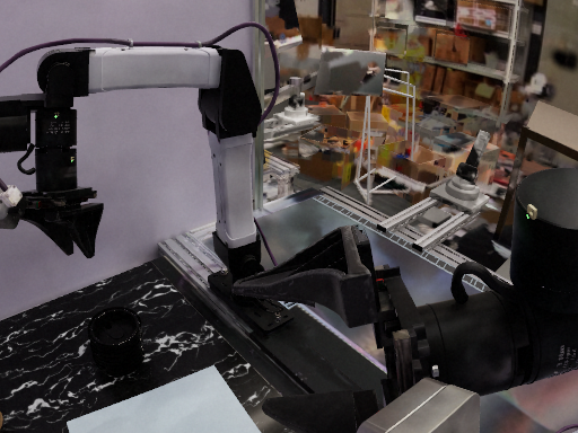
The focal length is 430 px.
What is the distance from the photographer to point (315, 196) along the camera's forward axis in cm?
124.6

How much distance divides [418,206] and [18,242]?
40.77 inches

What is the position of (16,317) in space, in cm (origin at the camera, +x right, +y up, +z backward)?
(-55.6, -20.4, -73.3)

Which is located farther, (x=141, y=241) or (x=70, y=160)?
(x=141, y=241)

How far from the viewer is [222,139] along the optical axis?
0.606 metres

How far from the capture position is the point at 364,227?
43.45 inches

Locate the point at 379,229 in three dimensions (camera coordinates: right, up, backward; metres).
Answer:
(0.235, -0.032, -1.091)

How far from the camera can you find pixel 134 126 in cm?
84.4

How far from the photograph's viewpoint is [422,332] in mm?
180

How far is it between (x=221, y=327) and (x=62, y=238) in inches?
13.98

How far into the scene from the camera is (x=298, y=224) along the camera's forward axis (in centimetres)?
110.0

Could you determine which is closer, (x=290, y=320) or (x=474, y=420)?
(x=474, y=420)

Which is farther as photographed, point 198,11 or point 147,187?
point 147,187

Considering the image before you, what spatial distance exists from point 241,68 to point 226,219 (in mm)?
246

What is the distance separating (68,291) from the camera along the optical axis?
876mm

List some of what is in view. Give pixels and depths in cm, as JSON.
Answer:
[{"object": "black cup lid", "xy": [125, 333], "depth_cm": 64.3}]

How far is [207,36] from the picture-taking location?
86.8cm

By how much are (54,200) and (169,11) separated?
0.521 metres
